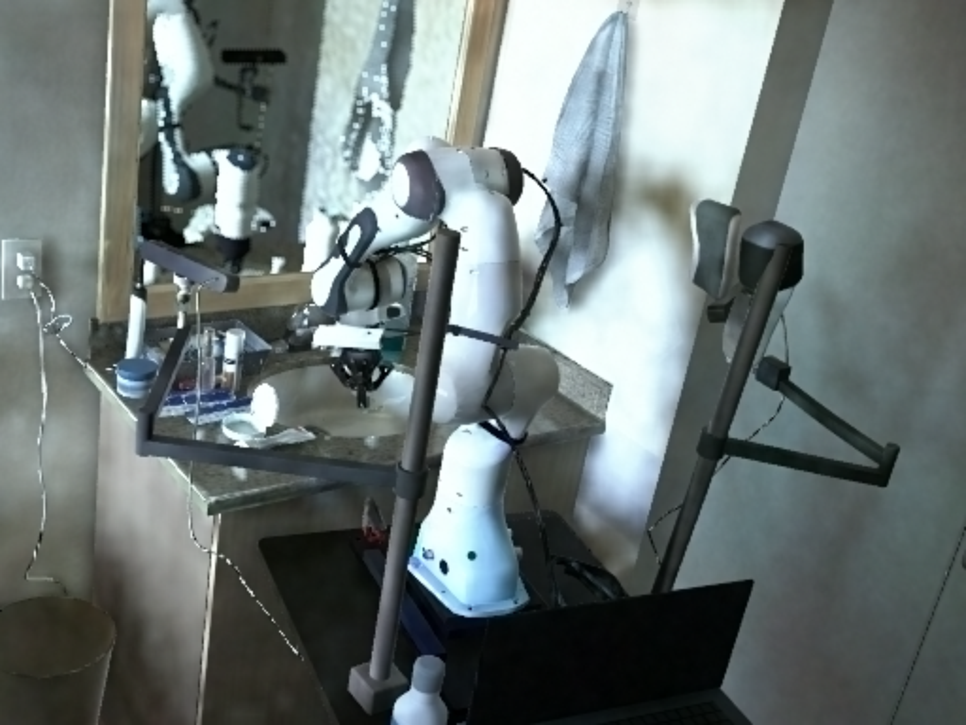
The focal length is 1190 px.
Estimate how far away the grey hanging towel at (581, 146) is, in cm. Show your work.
Actual size ≈ 55.5 cm
Endpoints: (564, 309), (594, 34)
Size in pixels = sqrt((594 - 564)^2 + (309 - 34)^2) = 277 px
Depth = focal length * actual size / size in pixels = 1190 * 55.5 / 277 = 238.4 cm
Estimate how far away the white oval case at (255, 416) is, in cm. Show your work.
Actual size ≈ 10.7 cm
Endpoints: (232, 438), (277, 398)
Size in pixels = sqrt((277 - 232)^2 + (438 - 398)^2) = 60 px
Depth = focal length * actual size / size in pixels = 1190 * 10.7 / 60 = 212.2 cm
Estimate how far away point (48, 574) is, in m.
2.482
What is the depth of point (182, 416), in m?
2.177
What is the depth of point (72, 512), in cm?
245.4
